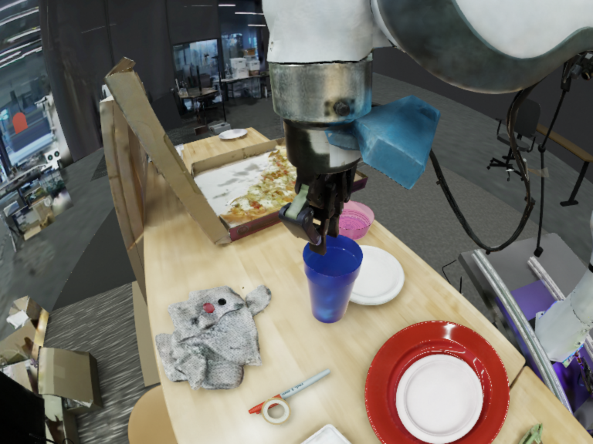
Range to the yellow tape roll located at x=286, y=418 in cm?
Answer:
29.8
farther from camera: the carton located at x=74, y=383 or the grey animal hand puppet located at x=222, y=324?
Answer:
carton
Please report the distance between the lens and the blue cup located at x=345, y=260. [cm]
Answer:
42.3
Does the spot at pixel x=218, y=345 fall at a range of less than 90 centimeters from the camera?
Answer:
yes
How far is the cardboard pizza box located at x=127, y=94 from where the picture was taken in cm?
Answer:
32.7
